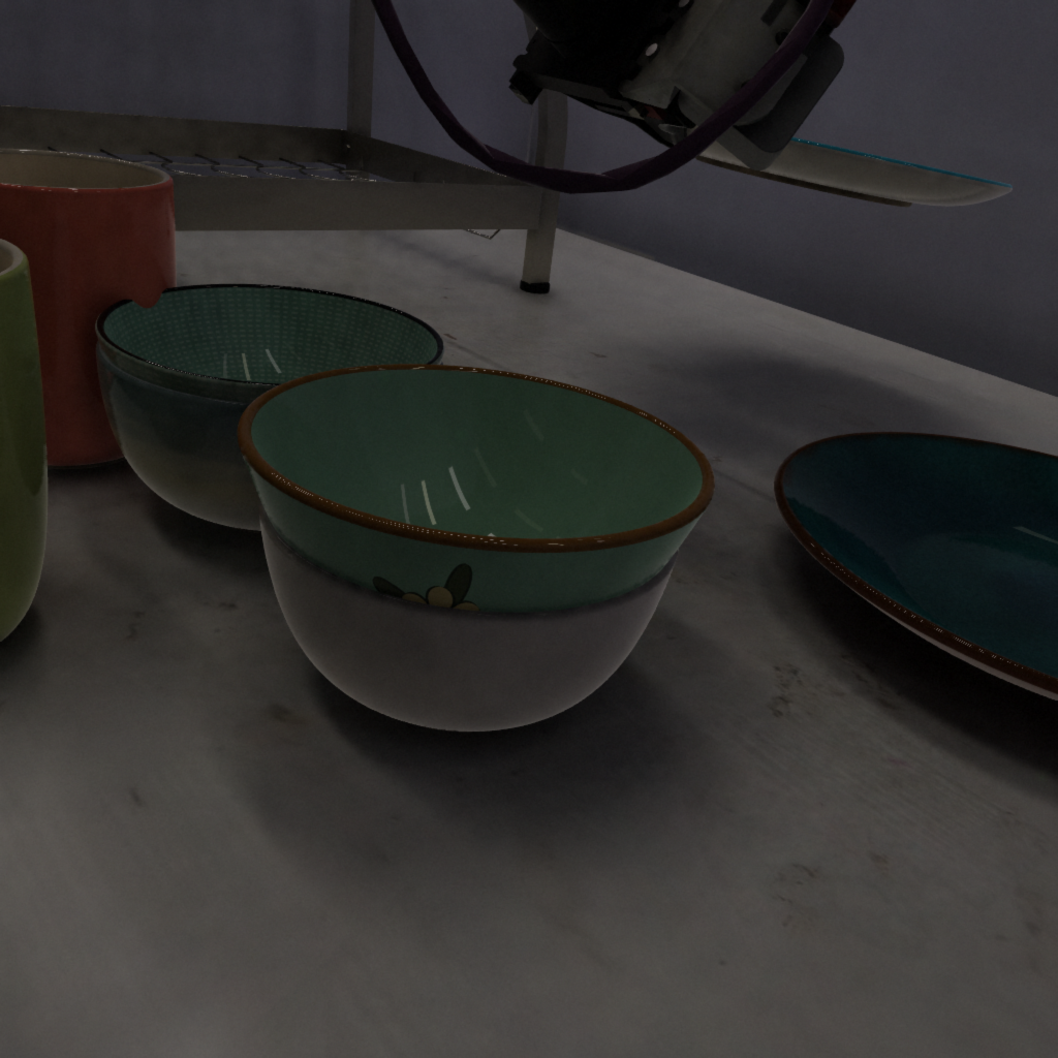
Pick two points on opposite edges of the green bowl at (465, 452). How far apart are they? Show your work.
Actual size ≈ 10.3 cm
Opposite edges: (244, 460), (700, 517)
Apparent size = √((700 − 244)² + (517 − 460)²) = 460 px
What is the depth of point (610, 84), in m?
0.352
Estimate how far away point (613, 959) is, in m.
0.192
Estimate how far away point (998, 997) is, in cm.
19.7
